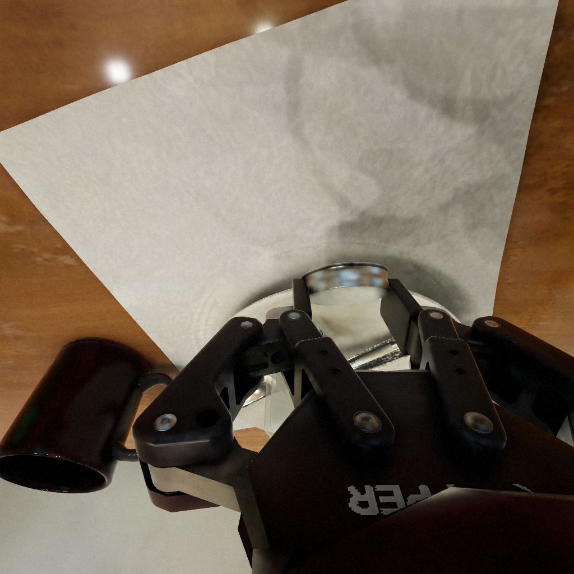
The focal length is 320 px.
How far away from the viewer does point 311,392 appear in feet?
0.310

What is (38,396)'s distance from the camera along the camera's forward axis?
0.796 feet

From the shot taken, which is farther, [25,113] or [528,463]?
[25,113]

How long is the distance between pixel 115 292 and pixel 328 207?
171mm

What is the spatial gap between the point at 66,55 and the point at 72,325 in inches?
7.95

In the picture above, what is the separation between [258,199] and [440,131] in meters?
0.106

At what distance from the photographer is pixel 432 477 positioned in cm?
6.9

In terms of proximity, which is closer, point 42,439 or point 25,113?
point 25,113

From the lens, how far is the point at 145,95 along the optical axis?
0.524 ft

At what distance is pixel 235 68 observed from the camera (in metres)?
0.152

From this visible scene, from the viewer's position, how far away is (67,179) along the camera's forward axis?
0.617 feet

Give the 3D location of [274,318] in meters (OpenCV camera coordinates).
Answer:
(-0.005, 0.013, 0.135)

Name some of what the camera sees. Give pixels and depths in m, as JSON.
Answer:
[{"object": "black mug", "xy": [64, 427], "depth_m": 0.226}]

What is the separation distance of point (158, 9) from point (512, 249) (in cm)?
24.5

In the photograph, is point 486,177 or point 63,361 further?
point 63,361

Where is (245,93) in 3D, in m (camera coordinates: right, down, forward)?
(-0.021, -0.095, 0.159)

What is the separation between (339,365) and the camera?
0.301ft

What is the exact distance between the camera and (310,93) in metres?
0.160
